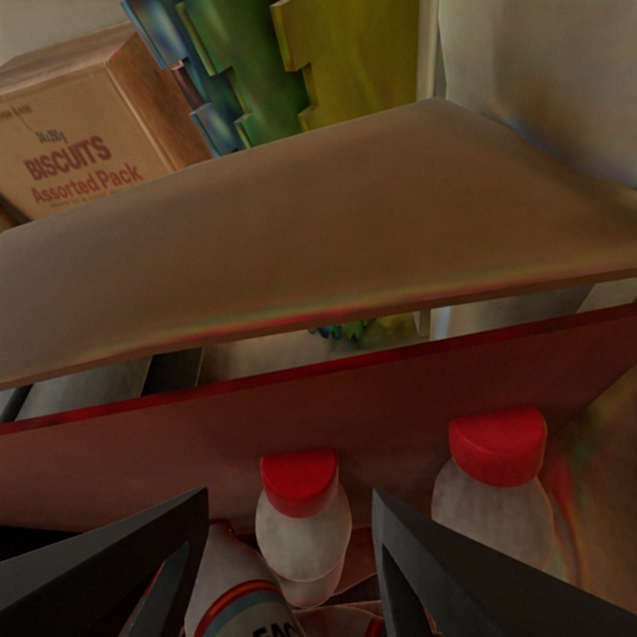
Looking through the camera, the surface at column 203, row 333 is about 7.7 centimetres away.
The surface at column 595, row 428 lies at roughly 10.1 centimetres from the camera.
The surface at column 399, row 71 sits 30.4 centimetres from the camera.
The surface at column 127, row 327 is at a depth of 8.6 centimetres.
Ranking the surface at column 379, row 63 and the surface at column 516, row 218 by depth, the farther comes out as the surface at column 379, row 63.
